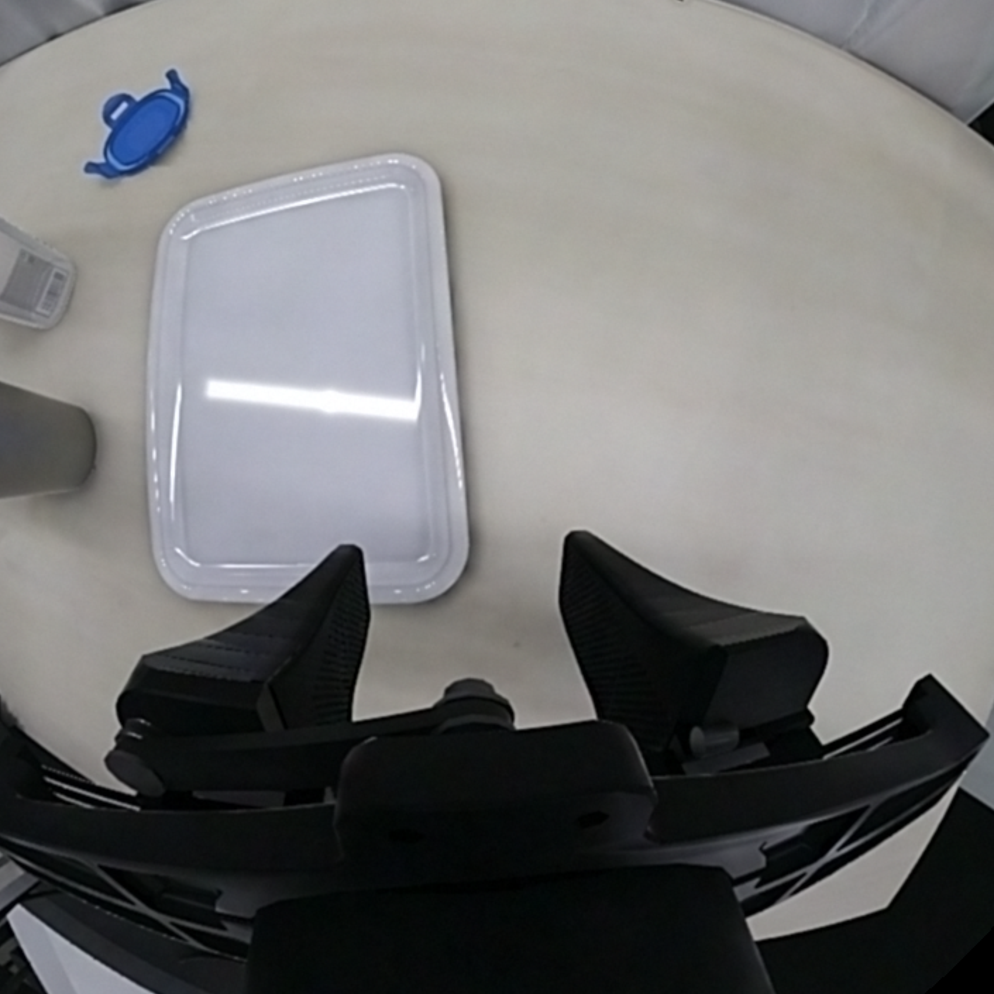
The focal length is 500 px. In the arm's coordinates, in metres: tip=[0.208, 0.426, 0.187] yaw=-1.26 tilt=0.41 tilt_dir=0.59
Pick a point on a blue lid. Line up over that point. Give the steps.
Blue lid: at (147, 117)
Going straight down, the gripper lands at: (483, 523)
Gap right in the image ≈ -0.260 m
Gap up in the image ≈ 0.329 m
Image right, in the arm's axes = (cos(yaw), sin(yaw)) = (cos(-1.26), sin(-1.26)) = (0.306, -0.952)
Image up, in the arm's axes = (-sin(yaw), cos(yaw)) = (0.952, 0.306)
Move = gap right × image right + gap up × image up = -0.260 × (0.306, -0.952) + 0.329 × (0.952, 0.306) = (0.234, 0.348) m
Goal = tip + move = (0.208, 0.426) + (0.234, 0.348) = (0.442, 0.774) m
Length of the move = √(0.234² + 0.348²) = 0.419 m
Lined up before moving (within 0.02 m)? 0.419 ≥ 0.02, so no
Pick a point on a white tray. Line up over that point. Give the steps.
White tray: at (278, 396)
Going straight down, the gripper lands at: (483, 523)
Gap right in the image ≈ -0.112 m
Gap up in the image ≈ 0.074 m
Image right, in the arm's axes = (cos(yaw), sin(yaw)) = (cos(-1.26), sin(-1.26)) = (0.306, -0.952)
Image up, in the arm's axes = (-sin(yaw), cos(yaw)) = (0.952, 0.306)
Move = gap right × image right + gap up × image up = -0.112 × (0.306, -0.952) + 0.074 × (0.952, 0.306) = (0.036, 0.129) m
Goal = tip + move = (0.208, 0.426) + (0.036, 0.129) = (0.244, 0.555) m
Length of the move = √(0.036² + 0.129²) = 0.134 m
Lined up before moving (within 0.02 m)? 0.134 ≥ 0.02, so no
